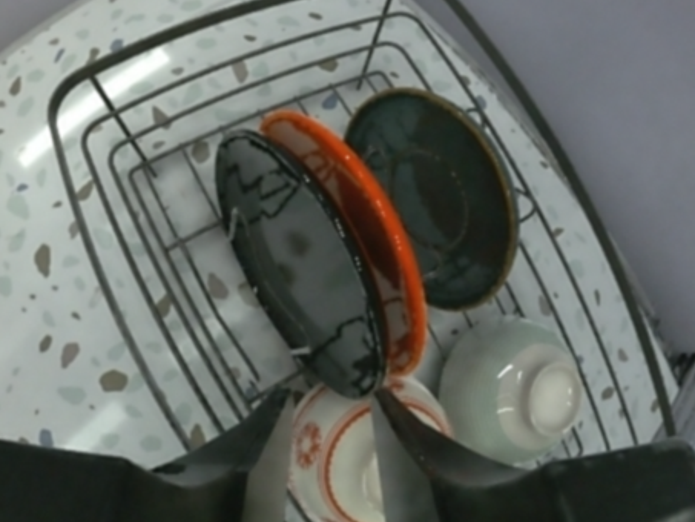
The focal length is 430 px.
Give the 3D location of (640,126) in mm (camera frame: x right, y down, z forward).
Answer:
(272, -131, 323)

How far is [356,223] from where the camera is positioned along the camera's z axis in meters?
0.209

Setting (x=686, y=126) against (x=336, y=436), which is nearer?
(x=336, y=436)

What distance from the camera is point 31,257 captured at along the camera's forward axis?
25.0 centimetres

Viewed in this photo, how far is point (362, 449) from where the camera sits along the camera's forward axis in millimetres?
207

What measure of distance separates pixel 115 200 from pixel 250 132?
0.532ft

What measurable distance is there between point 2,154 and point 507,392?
16.07 inches

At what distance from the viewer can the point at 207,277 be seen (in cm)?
28.0

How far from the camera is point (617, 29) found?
0.280 m

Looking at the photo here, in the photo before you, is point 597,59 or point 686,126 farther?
point 597,59

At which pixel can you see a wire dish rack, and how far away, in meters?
(646, 343), 0.229 meters

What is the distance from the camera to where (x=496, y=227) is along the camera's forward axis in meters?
0.221

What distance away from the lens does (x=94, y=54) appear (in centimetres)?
29.0

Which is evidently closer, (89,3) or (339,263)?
(339,263)

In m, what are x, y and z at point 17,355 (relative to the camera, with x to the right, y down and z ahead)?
(-0.233, 0.061, 0.234)

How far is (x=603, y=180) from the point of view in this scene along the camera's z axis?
0.398m

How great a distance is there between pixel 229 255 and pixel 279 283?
0.154 ft

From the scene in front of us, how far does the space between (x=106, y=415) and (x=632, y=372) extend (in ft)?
1.554
